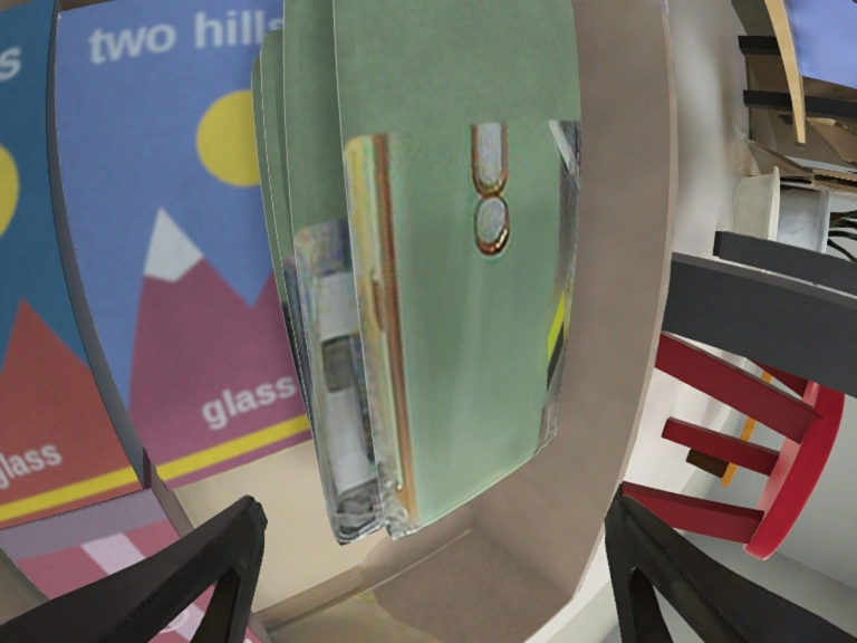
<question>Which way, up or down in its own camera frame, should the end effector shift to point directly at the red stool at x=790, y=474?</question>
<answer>Move down in the image.</answer>
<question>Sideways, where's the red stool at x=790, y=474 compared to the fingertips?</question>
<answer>38.3 cm to the right to line up with the red stool at x=790, y=474.</answer>
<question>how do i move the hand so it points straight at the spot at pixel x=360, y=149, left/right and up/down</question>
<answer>It needs 1.8 cm to the left and 8.5 cm up.</answer>
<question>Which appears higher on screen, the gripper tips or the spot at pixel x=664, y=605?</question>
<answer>In the shot, the gripper tips appear higher than the spot at pixel x=664, y=605.</answer>
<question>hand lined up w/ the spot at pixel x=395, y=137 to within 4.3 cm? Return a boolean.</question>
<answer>False</answer>
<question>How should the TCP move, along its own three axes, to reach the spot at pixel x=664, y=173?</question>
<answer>9.0 cm to the right, 8.5 cm up and 8.6 cm forward in the gripper frame.</answer>
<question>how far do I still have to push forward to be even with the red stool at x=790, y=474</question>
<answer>14.2 cm.</answer>
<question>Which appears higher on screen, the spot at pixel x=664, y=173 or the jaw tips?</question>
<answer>In the picture, the spot at pixel x=664, y=173 appears higher than the jaw tips.</answer>
